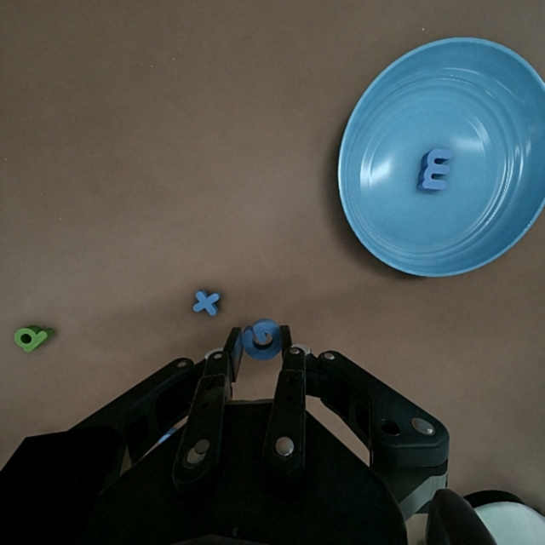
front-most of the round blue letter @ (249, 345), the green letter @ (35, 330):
round blue letter
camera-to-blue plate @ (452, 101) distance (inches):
7.5
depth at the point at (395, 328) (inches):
9.0
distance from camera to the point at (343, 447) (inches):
2.5
